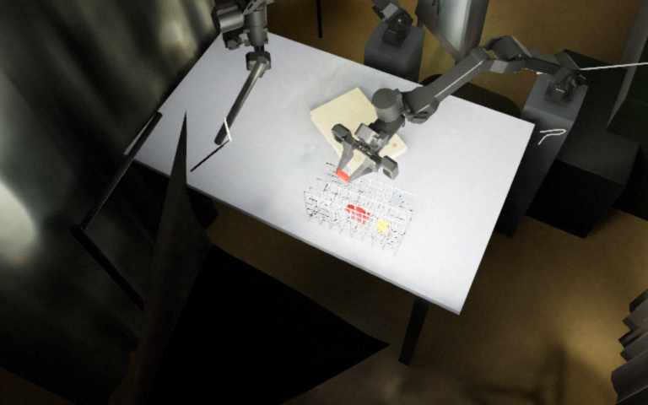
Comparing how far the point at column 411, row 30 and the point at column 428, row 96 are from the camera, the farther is the point at column 411, row 30.
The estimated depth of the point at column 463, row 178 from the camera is 163 cm.
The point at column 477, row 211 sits 158 cm from the camera.
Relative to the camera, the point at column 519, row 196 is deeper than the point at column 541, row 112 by 38 cm.
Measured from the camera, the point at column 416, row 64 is 196 cm away.
